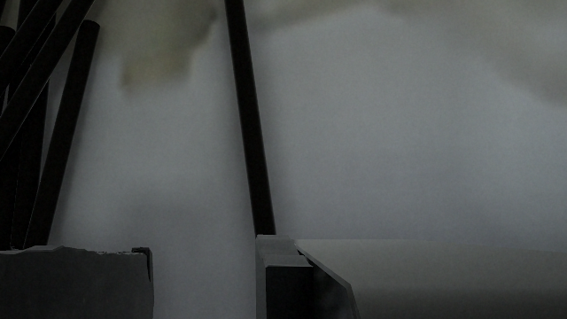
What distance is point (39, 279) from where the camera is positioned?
5.3 cm

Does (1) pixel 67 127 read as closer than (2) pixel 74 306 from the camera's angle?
No

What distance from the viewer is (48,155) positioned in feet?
0.418

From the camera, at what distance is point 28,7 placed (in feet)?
0.460

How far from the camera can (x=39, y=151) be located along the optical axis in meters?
0.130

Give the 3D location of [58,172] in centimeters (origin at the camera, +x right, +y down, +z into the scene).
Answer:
(-4.4, 0.3, 12.6)

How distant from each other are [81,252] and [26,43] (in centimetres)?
8.4

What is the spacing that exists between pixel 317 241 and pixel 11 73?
104mm

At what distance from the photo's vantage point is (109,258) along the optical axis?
7.3 cm

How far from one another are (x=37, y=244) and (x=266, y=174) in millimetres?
45

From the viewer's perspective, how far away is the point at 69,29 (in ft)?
0.440

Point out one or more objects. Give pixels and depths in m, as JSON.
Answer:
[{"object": "black straw", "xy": [31, 34], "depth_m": 0.134}]

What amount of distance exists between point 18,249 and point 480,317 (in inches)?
4.80

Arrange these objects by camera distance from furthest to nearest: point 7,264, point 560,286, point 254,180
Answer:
point 254,180 → point 7,264 → point 560,286

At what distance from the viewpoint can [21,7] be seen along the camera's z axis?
0.140 m

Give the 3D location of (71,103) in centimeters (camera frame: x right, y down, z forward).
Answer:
(-4.4, -1.2, 13.1)

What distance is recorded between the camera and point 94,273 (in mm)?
68

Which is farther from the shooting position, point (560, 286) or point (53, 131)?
point (53, 131)
